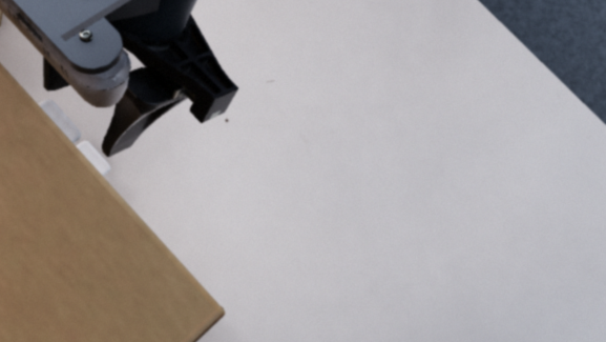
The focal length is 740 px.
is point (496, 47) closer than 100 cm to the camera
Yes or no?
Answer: Yes.
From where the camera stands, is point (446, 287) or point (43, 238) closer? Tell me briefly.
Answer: Point (43, 238), it seems.
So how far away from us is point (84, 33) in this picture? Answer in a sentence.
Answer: I'd say 30.2 cm.
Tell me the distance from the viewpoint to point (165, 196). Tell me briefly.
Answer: 59.4 cm, roughly.
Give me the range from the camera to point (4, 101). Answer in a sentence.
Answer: It's roughly 30.9 cm from the lens.
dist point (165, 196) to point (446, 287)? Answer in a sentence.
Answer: I get 24.5 cm.
